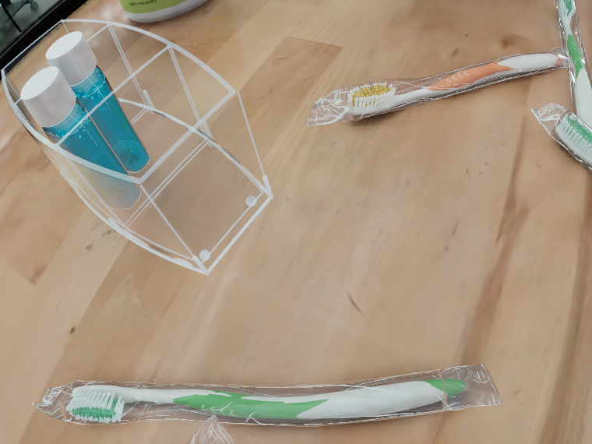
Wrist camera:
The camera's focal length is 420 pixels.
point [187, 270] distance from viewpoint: 21 centimeters
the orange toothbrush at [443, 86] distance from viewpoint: 24 centimeters
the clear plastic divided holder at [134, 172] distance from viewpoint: 21 centimeters
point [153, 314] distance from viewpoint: 20 centimeters
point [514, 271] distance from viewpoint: 19 centimeters
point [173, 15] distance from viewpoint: 35 centimeters
